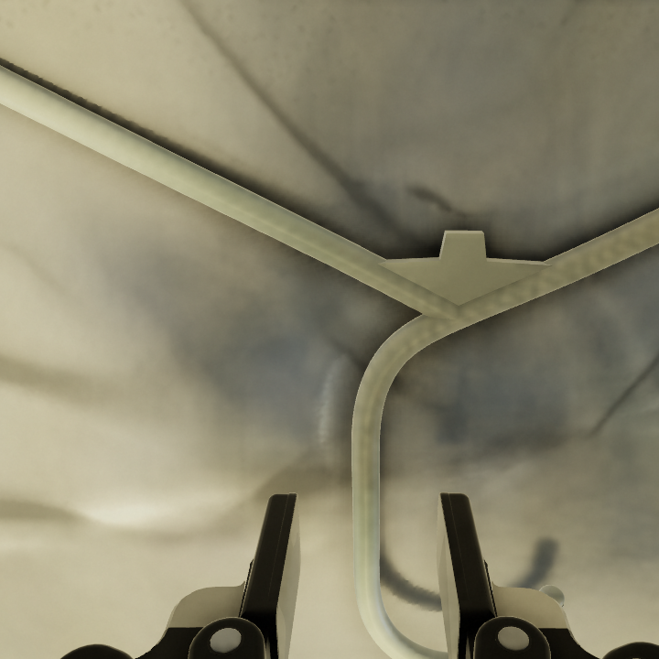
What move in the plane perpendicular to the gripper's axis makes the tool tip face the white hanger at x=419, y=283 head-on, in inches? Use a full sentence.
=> Getting the TCP in line with the white hanger takes 0.4 in to the right and 2.2 in up.
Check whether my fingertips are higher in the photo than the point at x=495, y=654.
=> Yes.
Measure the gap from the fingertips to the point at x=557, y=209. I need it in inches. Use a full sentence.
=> Measured at the fingertips, my distance to the point at x=557, y=209 is 3.3 in.
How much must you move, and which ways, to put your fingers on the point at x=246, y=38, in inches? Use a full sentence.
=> Relative to the jaws and in their own frame, the point at x=246, y=38 is 1.0 in to the left, 4.1 in up and 0.7 in forward.
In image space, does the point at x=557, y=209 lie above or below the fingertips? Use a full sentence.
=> The point at x=557, y=209 appears above the fingertips in the picture.
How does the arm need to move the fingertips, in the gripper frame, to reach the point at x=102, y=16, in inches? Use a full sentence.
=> From the current fingertip position, the point at x=102, y=16 is reached by moving 2.0 in to the left, 4.2 in up and 0.7 in forward.
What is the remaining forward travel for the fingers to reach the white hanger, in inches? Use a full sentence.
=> The remaining forward travel before the fingers are even with the white hanger is 0.5 in.
